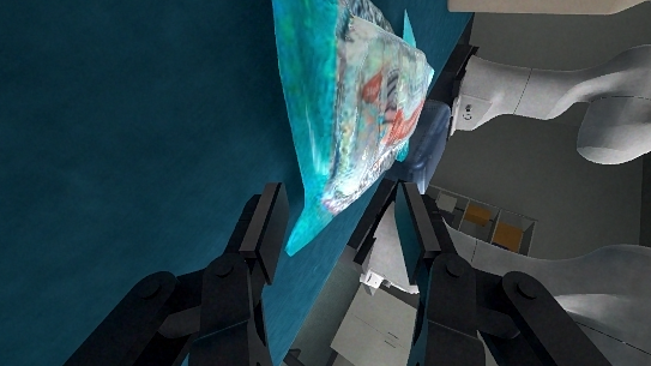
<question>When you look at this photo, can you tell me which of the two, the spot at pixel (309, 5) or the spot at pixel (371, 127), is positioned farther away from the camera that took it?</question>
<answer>The spot at pixel (371, 127).</answer>
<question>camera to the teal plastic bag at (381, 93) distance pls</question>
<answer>14.7 cm.</answer>
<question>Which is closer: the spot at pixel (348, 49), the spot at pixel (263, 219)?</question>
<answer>The spot at pixel (263, 219).</answer>
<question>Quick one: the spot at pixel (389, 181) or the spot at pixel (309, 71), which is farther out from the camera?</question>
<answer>The spot at pixel (389, 181).</answer>
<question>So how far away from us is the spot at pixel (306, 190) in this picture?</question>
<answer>15.6 cm.</answer>
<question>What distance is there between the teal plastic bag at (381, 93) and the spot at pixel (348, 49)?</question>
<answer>3.5 cm.</answer>
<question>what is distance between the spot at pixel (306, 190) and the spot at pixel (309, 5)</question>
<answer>9.7 cm.</answer>
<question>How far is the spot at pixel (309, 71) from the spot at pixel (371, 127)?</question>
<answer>5.1 cm.</answer>
